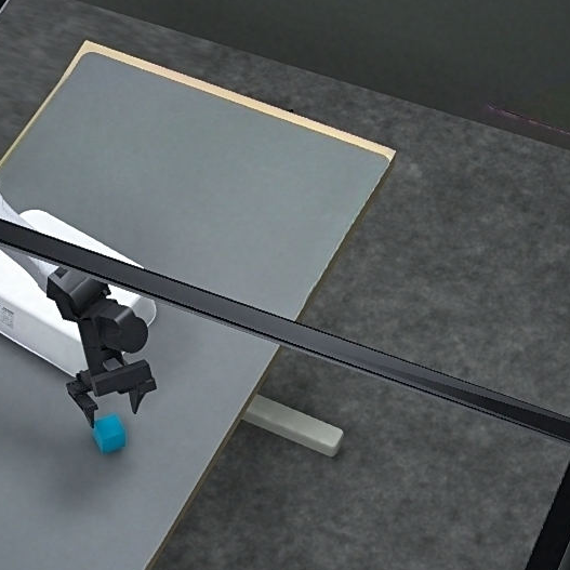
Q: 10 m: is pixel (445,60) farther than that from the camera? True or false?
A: False.
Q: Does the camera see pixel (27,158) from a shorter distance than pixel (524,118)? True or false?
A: True.
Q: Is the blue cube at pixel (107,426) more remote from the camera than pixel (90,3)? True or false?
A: False.
